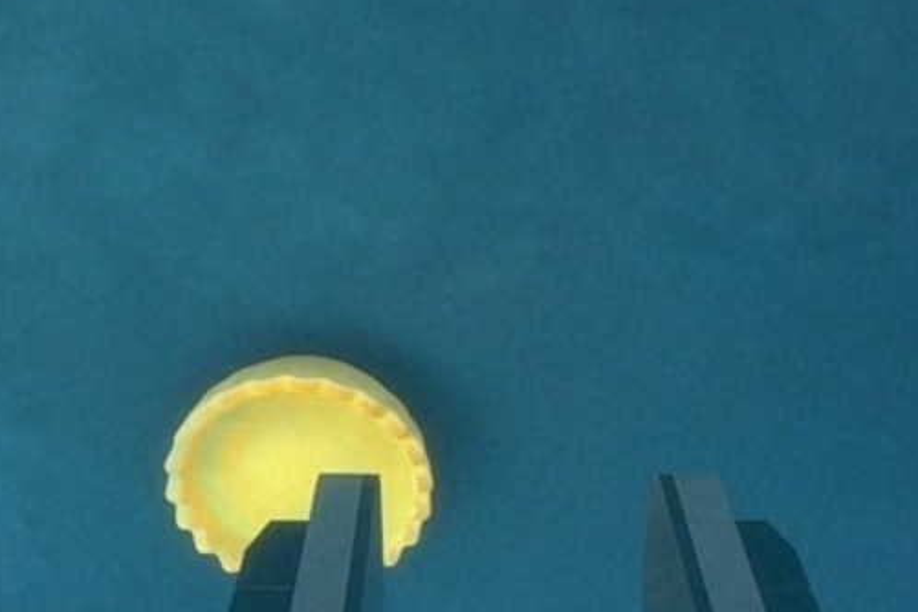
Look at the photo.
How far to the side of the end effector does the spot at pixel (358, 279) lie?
Left: 1.0 inches.
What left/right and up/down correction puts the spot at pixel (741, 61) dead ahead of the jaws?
Right: 1.5 inches; up: 1.3 inches.
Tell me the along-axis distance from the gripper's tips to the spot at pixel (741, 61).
Around 3.3 inches.
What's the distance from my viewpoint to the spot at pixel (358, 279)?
Around 8.4 inches.
